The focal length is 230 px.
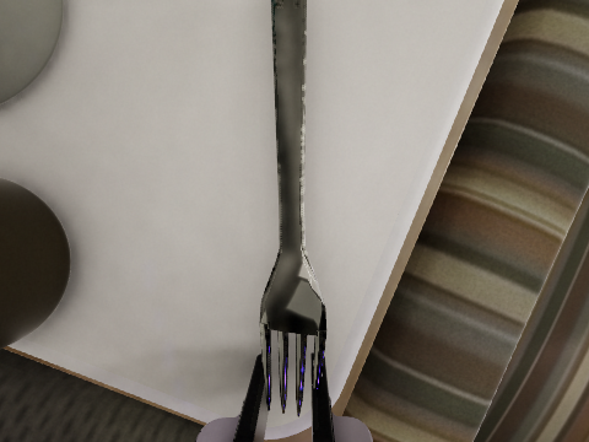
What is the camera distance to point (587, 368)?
1.191 feet

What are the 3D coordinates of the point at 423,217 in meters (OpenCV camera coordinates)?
(0.094, -0.003, 0.162)

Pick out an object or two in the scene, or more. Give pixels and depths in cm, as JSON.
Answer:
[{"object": "fork", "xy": [286, 310], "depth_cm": 8.0}]

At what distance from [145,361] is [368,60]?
0.629 feet

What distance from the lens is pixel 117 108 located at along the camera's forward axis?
0.397ft

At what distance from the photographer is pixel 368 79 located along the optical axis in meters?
0.117

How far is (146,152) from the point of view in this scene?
0.121 meters

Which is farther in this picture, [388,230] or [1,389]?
[1,389]

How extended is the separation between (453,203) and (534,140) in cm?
7.4

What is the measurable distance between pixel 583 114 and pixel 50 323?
369 mm

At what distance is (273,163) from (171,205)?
0.183ft

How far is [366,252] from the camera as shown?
11.9 cm

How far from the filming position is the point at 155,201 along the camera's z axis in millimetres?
121

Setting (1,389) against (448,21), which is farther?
(1,389)

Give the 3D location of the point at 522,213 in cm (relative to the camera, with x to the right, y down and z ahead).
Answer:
(17.6, -0.7, 16.9)

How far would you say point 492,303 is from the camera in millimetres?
174

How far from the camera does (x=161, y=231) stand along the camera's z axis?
12.1 centimetres

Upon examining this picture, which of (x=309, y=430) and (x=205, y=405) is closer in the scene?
(x=205, y=405)
